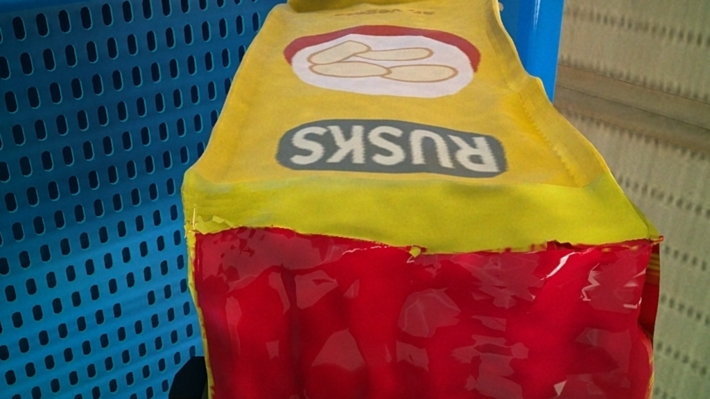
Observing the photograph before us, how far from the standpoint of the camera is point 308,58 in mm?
171

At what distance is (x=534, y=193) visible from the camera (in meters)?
0.10

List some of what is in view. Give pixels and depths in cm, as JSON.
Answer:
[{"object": "blue basket", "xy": [118, 157], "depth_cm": 28.3}]

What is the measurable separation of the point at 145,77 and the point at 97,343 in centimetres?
11.2

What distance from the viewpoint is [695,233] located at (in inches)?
35.53

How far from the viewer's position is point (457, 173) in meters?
0.11

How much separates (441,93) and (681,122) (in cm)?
83.1

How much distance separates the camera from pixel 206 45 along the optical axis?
11.37 inches

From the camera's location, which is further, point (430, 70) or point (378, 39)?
point (378, 39)

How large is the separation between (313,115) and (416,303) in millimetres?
52

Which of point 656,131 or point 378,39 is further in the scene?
point 656,131

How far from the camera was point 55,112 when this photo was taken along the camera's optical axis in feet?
0.86

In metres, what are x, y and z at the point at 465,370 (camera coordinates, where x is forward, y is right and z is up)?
(0.098, 0.015, -0.023)

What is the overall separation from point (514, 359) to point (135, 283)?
24.2cm

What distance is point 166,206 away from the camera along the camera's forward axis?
30.3cm

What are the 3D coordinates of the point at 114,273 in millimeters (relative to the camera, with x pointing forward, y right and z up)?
(299, -97, -30)

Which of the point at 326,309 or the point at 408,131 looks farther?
the point at 408,131

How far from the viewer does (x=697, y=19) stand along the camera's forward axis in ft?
2.76
